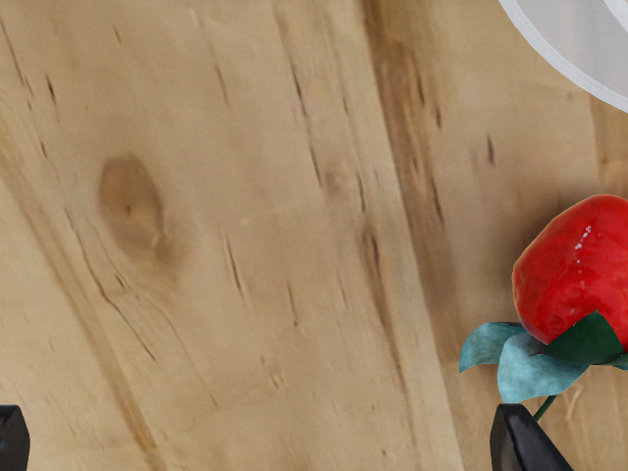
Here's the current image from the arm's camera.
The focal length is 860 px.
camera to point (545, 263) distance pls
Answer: 0.182 m
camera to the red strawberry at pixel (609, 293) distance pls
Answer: 0.175 m
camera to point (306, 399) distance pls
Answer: 0.240 m
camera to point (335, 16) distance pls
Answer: 0.183 m
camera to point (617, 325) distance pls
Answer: 0.176 m
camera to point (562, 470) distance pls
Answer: 0.115 m
